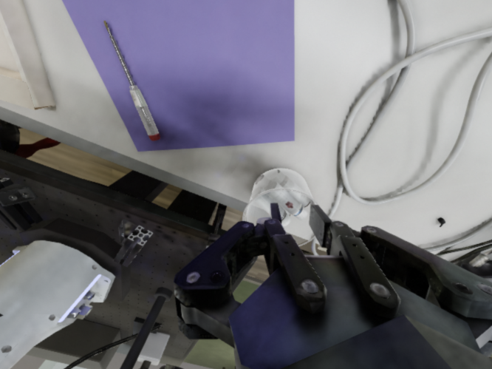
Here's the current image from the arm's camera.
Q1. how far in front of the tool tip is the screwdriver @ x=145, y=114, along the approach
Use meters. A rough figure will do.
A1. about 0.09 m

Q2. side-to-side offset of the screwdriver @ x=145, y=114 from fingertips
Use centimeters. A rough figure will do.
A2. 20 cm left

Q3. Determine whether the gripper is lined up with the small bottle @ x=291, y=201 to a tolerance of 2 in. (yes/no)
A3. yes

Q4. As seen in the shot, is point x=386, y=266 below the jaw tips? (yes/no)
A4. yes

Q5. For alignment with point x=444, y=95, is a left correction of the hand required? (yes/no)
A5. no

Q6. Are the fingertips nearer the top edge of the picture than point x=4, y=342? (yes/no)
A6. yes

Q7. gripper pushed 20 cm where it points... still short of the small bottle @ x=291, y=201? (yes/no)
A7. no

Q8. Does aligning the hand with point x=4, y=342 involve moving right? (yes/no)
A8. no

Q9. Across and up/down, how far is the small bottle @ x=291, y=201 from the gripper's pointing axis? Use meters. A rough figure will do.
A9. 0.01 m right; 0.02 m down

